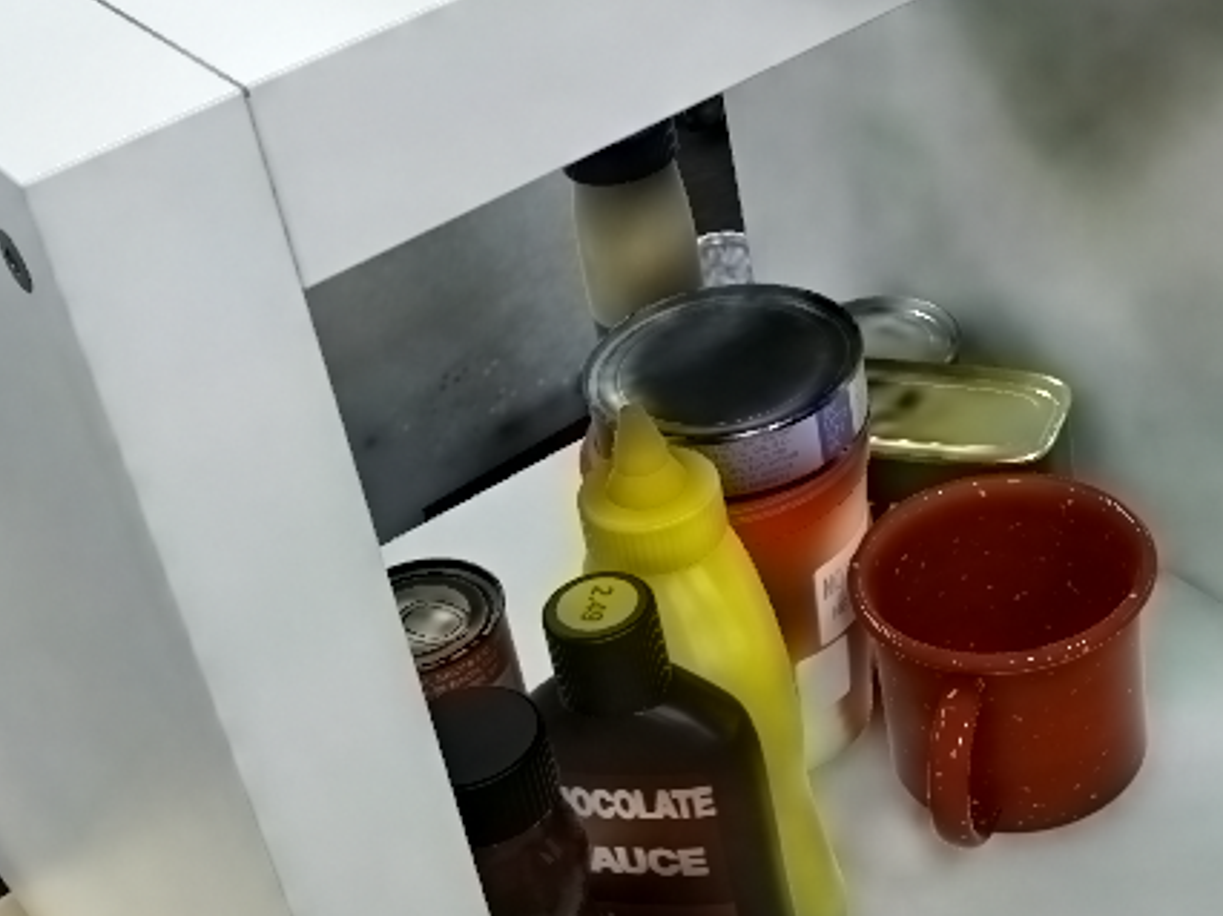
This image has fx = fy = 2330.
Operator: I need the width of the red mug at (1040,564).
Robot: 3.3 inches
